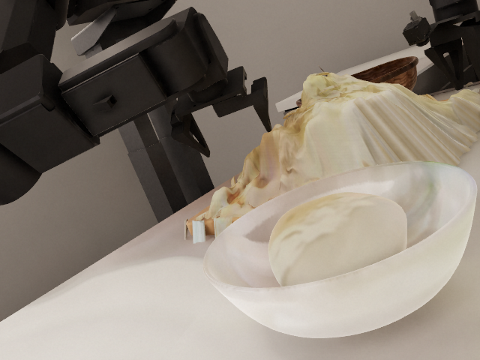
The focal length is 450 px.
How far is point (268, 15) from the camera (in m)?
2.491
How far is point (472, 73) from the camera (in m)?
1.369
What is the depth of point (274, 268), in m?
0.231
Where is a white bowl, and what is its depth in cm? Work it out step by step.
Location: (410, 280)
Edges: (221, 293), (473, 215)
Span in the image = sqrt((473 - 221)^2 + (293 - 215)^2) = 264 px
Real span: about 12.3 cm
Depth = focal length * real span / span in the image = 450 * 12.3 / 264 = 21.0 cm
